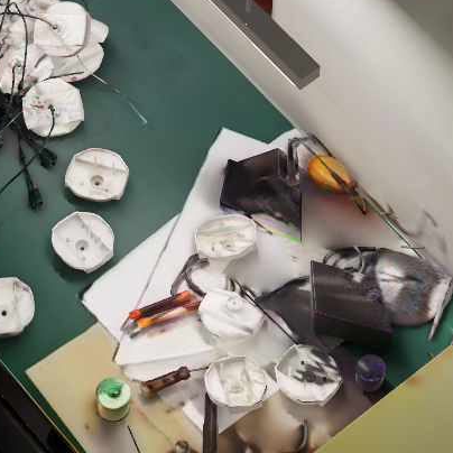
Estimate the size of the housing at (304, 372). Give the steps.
Real size ≈ 11.5 cm
Opposite edges: (282, 356), (333, 394)
Apparent size = √((333 - 282)² + (394 - 356)²) = 64 px
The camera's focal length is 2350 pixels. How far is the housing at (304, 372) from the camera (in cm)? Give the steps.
Distance = focal length × real size / apparent size = 2350 × 11.5 / 64 = 422.3 cm
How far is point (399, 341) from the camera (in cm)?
415.0
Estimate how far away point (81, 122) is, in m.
4.392
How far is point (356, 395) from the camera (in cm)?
408.8
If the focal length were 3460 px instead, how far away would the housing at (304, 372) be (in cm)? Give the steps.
Distance = focal length × real size / apparent size = 3460 × 11.5 / 64 = 621.7 cm
